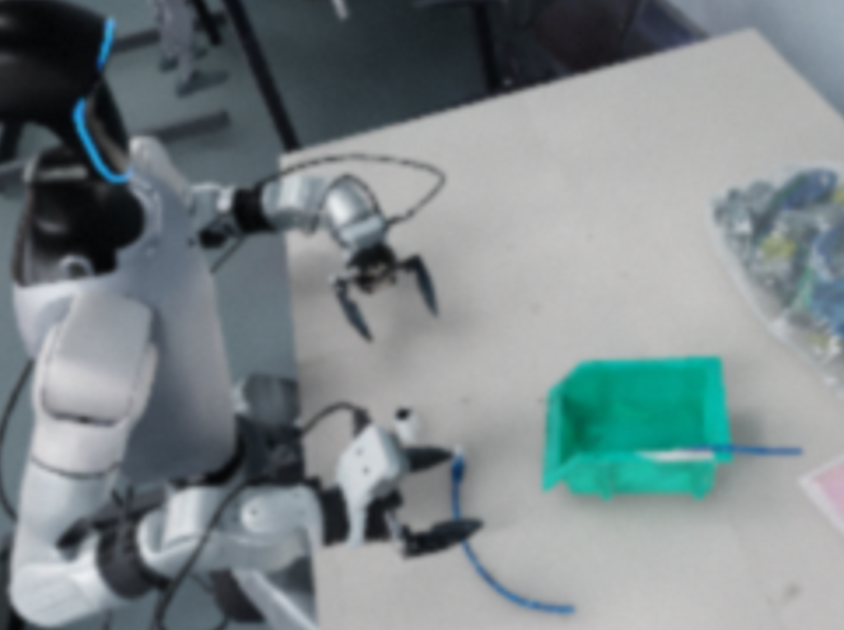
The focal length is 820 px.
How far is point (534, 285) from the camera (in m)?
1.033
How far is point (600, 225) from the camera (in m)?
1.088
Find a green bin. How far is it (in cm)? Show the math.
Pixel: (590, 404)
Opposite edges: (546, 428), (727, 428)
Span in the image = 727 − 546 = 181 px
Real span ≈ 17.9 cm
Distance = focal length × real span ÷ span in the image = 820 × 17.9 ÷ 181 = 81.1 cm
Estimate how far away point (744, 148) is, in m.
1.148
